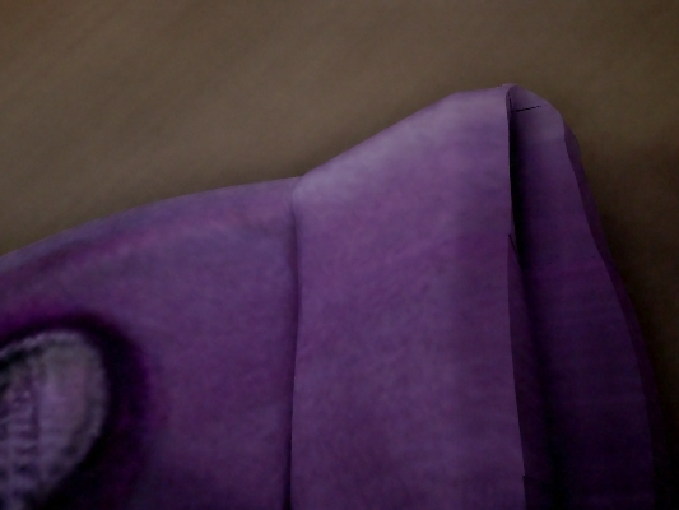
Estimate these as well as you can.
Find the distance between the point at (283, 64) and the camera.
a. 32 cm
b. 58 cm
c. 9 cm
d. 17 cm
d
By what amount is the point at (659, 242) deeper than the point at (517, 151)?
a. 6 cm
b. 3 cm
b
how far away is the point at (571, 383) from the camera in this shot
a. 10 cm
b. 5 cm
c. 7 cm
a
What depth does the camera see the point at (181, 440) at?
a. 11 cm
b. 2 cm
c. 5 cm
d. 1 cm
a
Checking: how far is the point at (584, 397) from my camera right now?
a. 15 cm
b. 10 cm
b
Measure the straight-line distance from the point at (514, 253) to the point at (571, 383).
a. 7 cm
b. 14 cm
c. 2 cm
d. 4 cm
c
